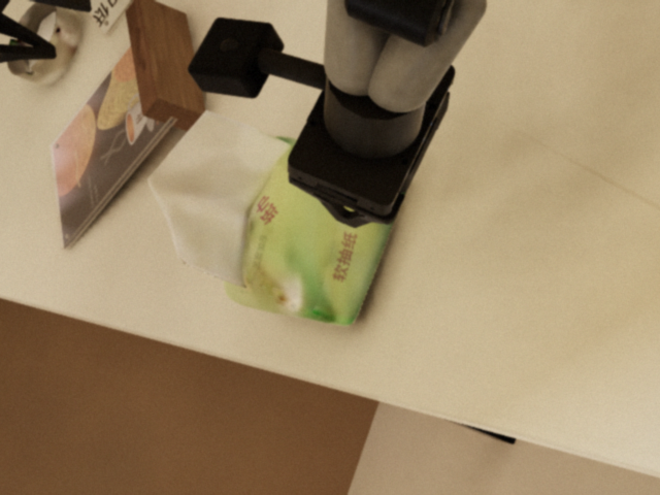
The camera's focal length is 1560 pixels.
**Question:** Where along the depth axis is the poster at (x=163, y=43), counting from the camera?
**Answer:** about 132.0 cm

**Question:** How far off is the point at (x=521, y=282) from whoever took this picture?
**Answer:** about 97.9 cm

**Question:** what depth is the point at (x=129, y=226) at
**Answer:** about 132.9 cm

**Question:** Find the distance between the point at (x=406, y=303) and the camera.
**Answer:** about 104.8 cm

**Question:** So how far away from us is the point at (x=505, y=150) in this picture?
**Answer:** about 102.9 cm

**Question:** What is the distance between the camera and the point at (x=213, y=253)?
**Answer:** about 105.8 cm

